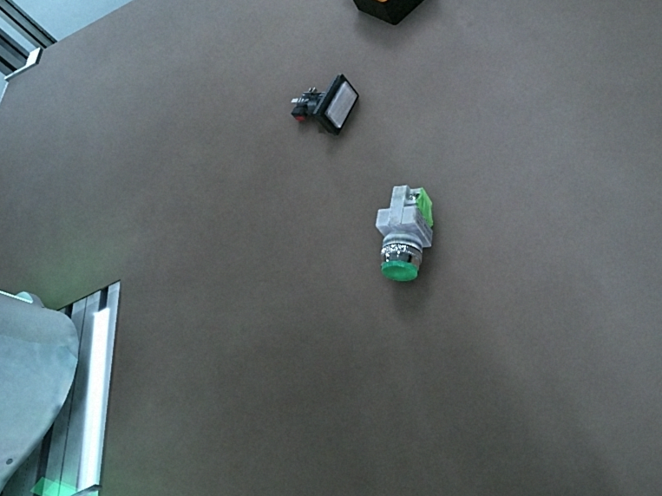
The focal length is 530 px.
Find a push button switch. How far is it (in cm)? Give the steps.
Position in the image: (401, 250)
Edge pixels: (404, 185), (404, 280)
Size in the image = 280 − 185 = 95 px
True size ≈ 6.8 cm
Depth = focal length × true size / size in the image = 530 × 6.8 / 95 = 37.9 cm
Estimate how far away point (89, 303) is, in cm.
49.7
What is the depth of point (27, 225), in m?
0.608
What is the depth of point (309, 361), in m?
0.375
